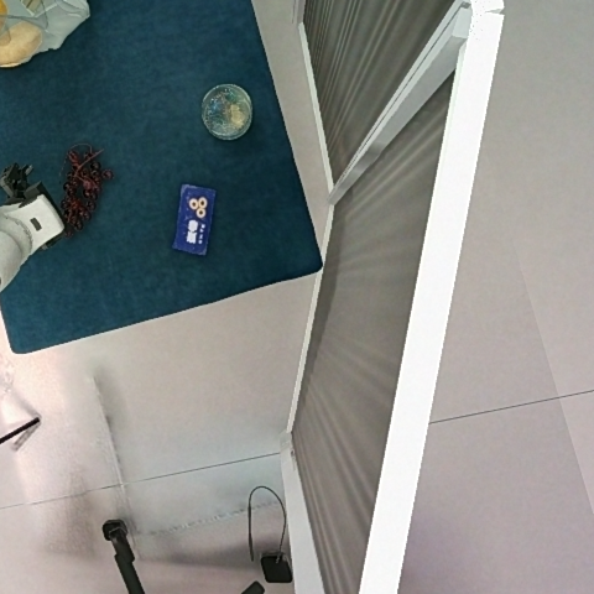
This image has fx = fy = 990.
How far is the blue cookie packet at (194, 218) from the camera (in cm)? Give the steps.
True size ≈ 12.3 cm
Edges: (189, 252), (199, 187)
Size in pixels = √((199 − 189)² + (252 − 187)²) = 66 px
Depth = focal length × true size / size in pixels = 990 × 12.3 / 66 = 184.5 cm
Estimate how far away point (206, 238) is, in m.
1.84
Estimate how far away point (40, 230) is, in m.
1.53
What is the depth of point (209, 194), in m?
1.84
